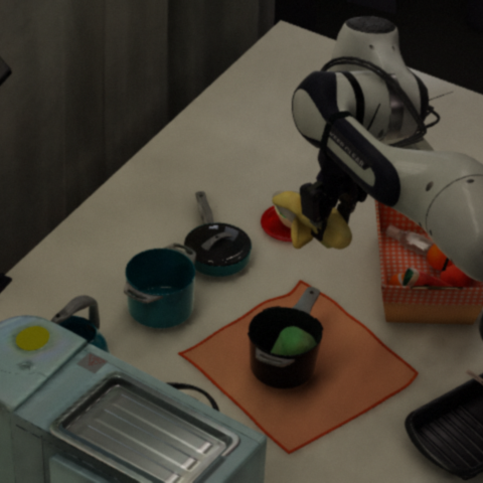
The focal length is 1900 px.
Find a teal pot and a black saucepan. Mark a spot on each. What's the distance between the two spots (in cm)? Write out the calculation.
Teal pot: pixel (159, 273), depth ≈ 314.1 cm
Black saucepan: pixel (298, 367), depth ≈ 295.2 cm
Offset in the image plane ≈ 26.9 cm
Depth offset = 314.1 − 295.2 = 18.9 cm
Distance = √(offset in the image plane² + depth offset²) = √(26.9² + 18.9²) = 32.9 cm
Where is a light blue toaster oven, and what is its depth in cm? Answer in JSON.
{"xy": [21, 396], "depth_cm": 266.2}
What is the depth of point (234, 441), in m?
2.623
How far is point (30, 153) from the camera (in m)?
3.291
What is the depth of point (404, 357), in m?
3.058
